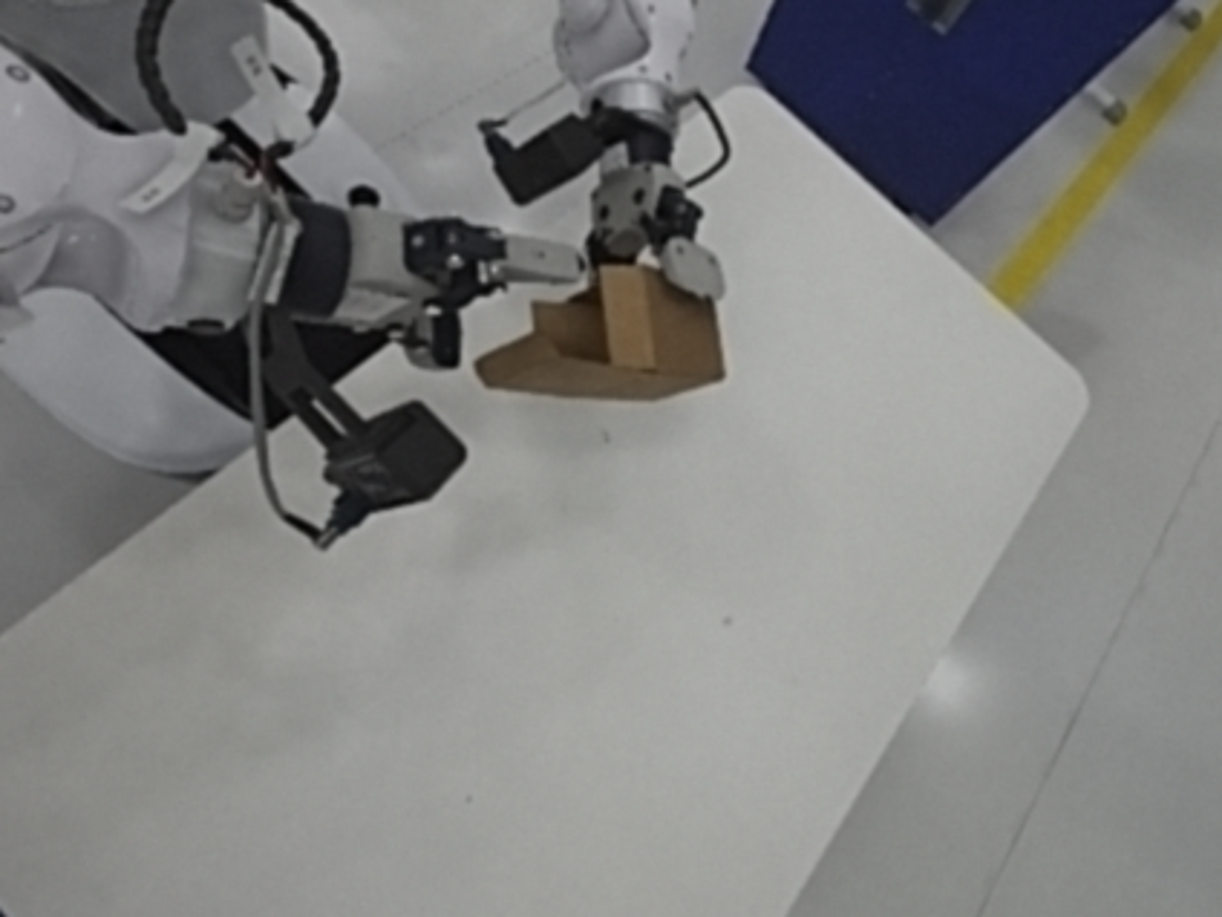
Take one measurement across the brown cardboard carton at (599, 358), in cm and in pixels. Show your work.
Real span ≈ 8.6 cm
Endpoints: (599, 283), (599, 400)
Apparent span = 400 − 283 = 117 px
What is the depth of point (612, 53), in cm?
49.6
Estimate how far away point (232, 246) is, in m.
0.25
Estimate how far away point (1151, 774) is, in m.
1.37
